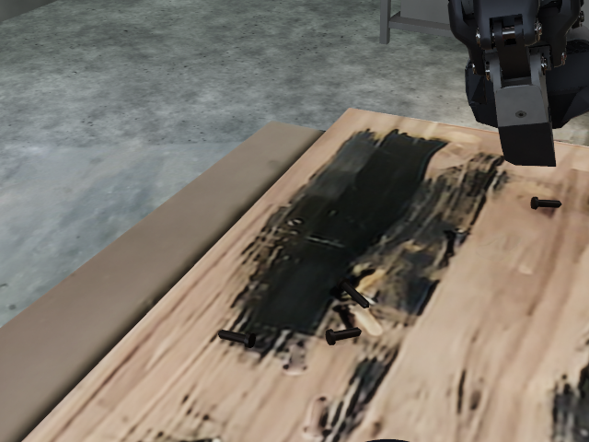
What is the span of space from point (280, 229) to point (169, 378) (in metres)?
0.107

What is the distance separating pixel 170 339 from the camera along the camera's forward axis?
1.014 ft

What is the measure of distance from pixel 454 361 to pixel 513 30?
12.8 centimetres

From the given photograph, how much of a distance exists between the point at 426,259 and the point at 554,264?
2.23 inches

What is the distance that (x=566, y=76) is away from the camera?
35.3 cm

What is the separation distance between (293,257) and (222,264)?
3.3 cm

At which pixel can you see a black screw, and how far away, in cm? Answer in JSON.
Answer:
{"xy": [228, 335], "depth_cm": 30.4}

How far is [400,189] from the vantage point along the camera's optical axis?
1.316ft

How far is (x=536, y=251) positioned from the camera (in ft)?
1.149

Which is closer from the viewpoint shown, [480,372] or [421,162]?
[480,372]

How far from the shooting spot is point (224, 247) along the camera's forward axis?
0.362 metres

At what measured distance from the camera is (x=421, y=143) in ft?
1.456

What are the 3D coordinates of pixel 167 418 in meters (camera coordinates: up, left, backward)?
(-0.071, 0.045, -0.274)

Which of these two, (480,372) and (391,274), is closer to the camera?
(480,372)

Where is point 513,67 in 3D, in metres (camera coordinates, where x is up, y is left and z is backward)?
(0.061, -0.088, -0.304)

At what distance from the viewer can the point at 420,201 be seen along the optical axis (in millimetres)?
391

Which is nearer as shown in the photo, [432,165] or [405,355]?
[405,355]

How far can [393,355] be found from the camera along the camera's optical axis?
11.67 inches
